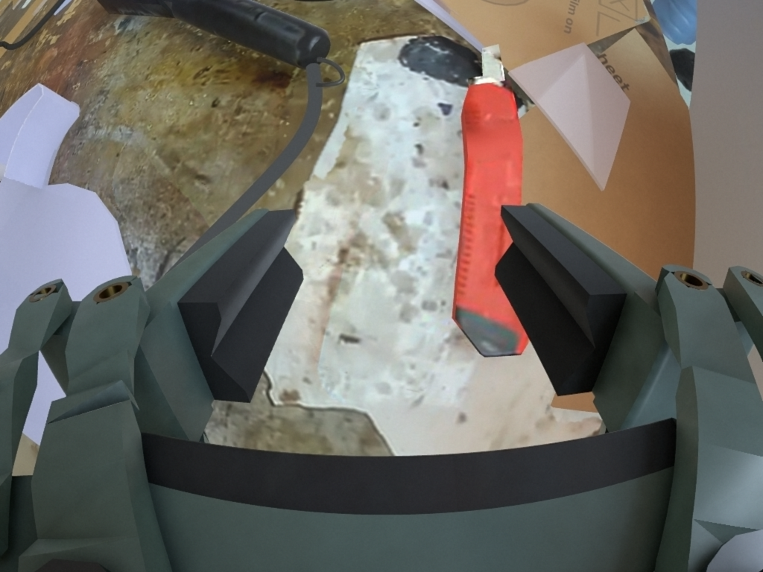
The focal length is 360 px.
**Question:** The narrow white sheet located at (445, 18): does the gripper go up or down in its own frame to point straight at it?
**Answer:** up

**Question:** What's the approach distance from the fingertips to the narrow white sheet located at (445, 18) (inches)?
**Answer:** 5.8

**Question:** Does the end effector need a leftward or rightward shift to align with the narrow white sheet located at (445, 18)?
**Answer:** right

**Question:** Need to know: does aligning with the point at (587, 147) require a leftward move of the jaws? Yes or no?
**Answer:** no

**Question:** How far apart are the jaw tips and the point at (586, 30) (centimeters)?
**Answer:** 23.0

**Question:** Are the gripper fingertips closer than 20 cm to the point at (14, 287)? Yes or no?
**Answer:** no

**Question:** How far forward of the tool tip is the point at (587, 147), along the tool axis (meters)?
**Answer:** 0.094

